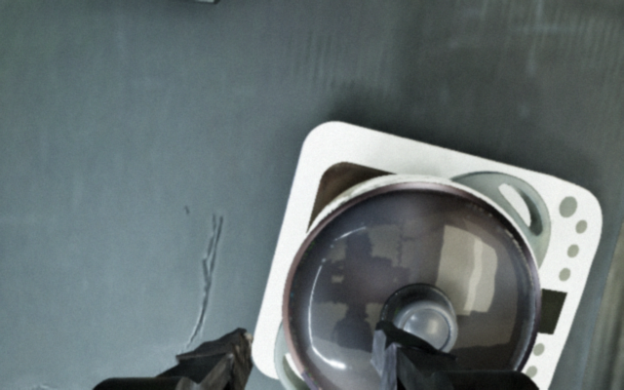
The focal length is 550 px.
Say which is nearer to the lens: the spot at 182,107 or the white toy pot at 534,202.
The white toy pot at 534,202

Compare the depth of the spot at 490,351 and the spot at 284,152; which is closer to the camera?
The spot at 490,351

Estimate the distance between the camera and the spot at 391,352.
About 16.1cm

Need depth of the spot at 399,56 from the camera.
About 32.6cm

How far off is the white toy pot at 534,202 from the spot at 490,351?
About 7.1cm

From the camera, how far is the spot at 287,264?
About 31.0cm

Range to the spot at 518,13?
About 32.3cm

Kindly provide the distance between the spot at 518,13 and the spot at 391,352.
About 24.4cm

